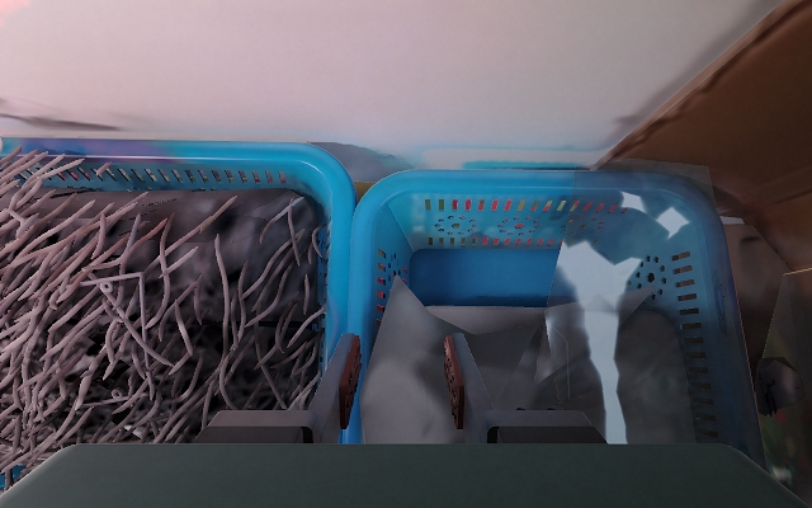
1. Is the separation between the point at (255, 136) and the tool tip below 20 centimeters? True or false?
True
2. The point at (448, 122): still ahead of the fingertips after they advance 4 centimeters in the direction they face? True or false?
True
3. In the picture from the camera on the wrist, what's the up/down difference between the point at (448, 122) and the gripper's direction line? Give it in cm.
up by 10.5
4. In a straight line, how far is the point at (32, 3) from the fingertips? Give it in cm. Just the number.
20.3
5. how far left-right is the point at (448, 122) relative to the hand
Give it in cm.
right by 2.6
